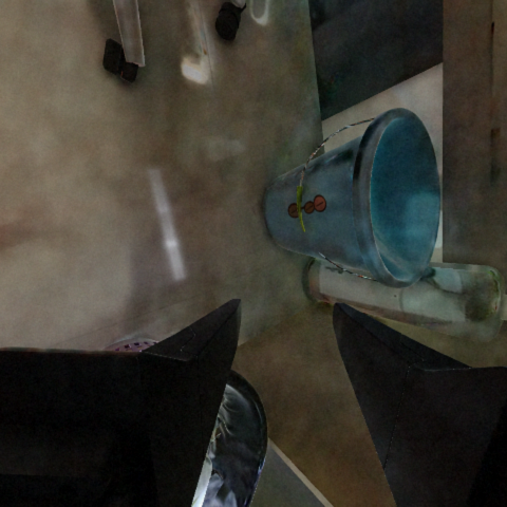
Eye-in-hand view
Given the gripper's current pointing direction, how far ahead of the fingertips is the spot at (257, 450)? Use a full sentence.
The spot at (257, 450) lies ahead of the gripper tips, along the gripper axis, by 143 mm.

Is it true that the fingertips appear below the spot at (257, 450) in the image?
No.

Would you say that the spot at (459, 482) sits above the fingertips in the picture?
No.

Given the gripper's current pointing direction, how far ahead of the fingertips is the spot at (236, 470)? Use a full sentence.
The spot at (236, 470) lies ahead of the gripper tips, along the gripper axis, by 145 mm.

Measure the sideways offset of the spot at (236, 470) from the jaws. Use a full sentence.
I need to move sideways to line up with the spot at (236, 470), and the move is 58 mm left.

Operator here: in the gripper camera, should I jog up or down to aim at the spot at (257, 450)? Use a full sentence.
In the camera picture, the vertical way to aim at the spot at (257, 450) is down.

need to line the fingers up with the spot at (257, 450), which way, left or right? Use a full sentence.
Relative to the end effector, the spot at (257, 450) falls on the left.

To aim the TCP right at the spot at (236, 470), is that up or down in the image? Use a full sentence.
In the camera picture, the vertical way to aim at the spot at (236, 470) is down.

